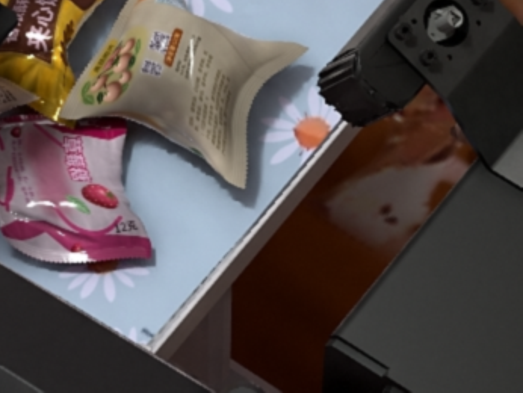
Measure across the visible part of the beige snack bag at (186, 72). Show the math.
Physical span ~ 9.7 cm
Edge pixels: (107, 36), (252, 102)
Span in pixels = sqrt((252 - 107)**2 + (102 - 36)**2) = 159 px
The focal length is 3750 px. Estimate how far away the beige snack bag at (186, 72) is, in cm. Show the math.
Distance = focal length * physical span / span in pixels = 3750 * 9.7 / 159 = 228.8 cm
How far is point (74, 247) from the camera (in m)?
2.13
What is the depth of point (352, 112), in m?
1.55
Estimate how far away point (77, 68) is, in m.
2.22
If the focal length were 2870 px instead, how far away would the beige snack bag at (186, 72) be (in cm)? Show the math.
Distance = focal length * physical span / span in pixels = 2870 * 9.7 / 159 = 175.1 cm
